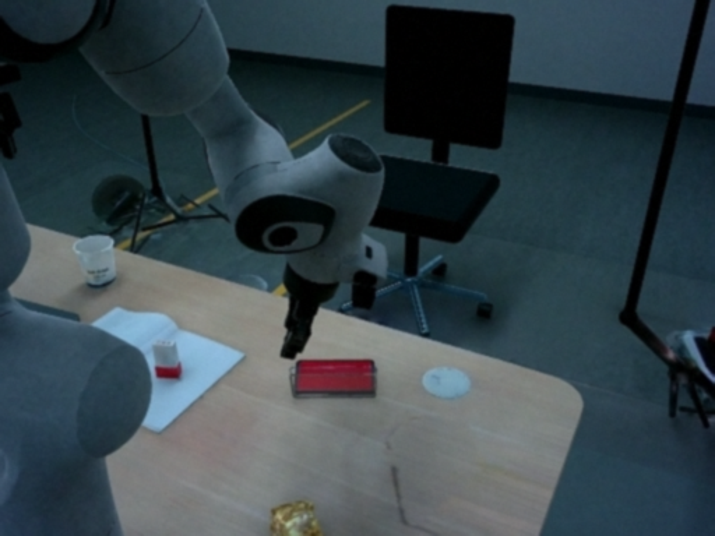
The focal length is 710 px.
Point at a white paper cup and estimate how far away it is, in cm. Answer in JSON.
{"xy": [94, 261], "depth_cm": 133.9}
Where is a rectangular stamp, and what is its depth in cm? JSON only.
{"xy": [171, 356], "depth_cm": 111.3}
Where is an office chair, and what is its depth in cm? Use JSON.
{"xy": [457, 62], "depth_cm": 229.2}
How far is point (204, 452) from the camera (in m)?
0.999
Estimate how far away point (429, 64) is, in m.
2.337
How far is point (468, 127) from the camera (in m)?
2.380
